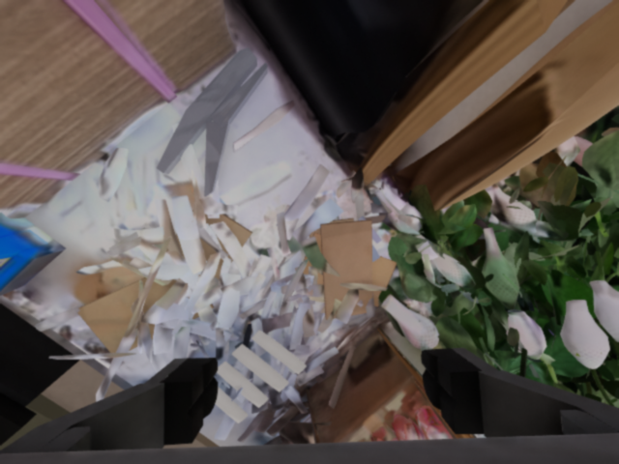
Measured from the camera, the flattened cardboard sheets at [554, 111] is 4.3 inches away.
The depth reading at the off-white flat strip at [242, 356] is 9.9 inches.
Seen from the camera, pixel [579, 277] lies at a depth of 11.1 inches.
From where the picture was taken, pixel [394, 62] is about 4.9 inches away.
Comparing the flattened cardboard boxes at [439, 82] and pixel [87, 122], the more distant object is pixel [87, 122].
